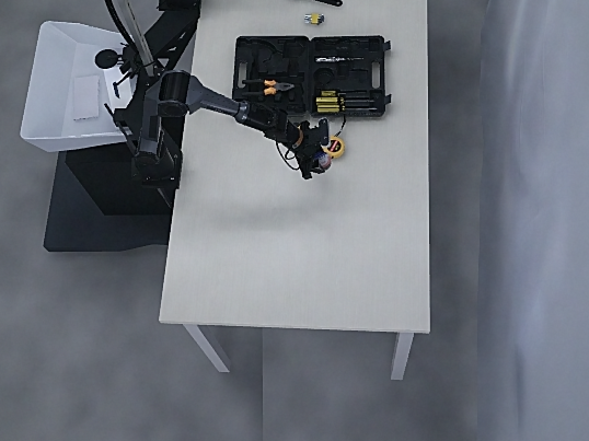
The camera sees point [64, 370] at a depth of 2.74 m.
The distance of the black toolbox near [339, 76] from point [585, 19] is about 0.76 m.
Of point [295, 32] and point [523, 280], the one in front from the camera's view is point [523, 280].
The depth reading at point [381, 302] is 1.98 m.
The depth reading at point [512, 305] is 2.11 m.
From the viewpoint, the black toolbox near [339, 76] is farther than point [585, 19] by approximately 0.58 m.
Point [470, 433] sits 2.55 m from the camera.
